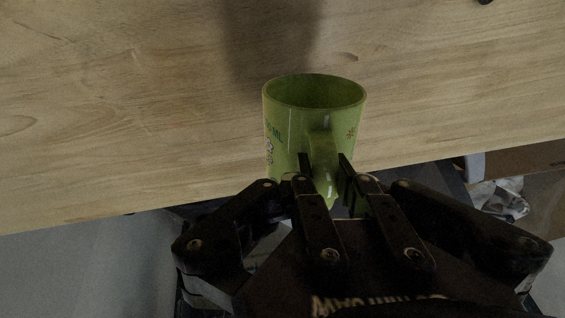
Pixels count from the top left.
Prompt: Which is nearer to the camera, would you say: point (338, 140) or point (462, 274)? Use a full sentence.
Response: Looking at point (338, 140) and point (462, 274), what sits nearer the lens is point (462, 274).

Prompt: How far off is point (463, 307) from whoever took this picture? Use a full sentence.
Response: Seen from the camera, point (463, 307) lies at a depth of 36 millimeters.

Prompt: Is point (422, 258) more in the foreground than point (405, 199)?
Response: Yes

Prompt: What's the distance to point (151, 254) from the camera position? Use a full sentence.
Response: In this image, the depth of point (151, 254) is roughly 1590 millimeters.

Prompt: Distance from point (112, 9) to point (338, 140)? Tell me briefly.
Response: Straight-line distance, point (338, 140) to point (112, 9): 212 millimeters.

Prompt: Does point (112, 9) lie beyond 100 millimeters of the camera?
Response: Yes

Prompt: What's the 3D distance point (462, 274) to point (405, 199)? Use a full sentence.
Response: The direct distance between point (462, 274) and point (405, 199) works out to 47 millimeters.

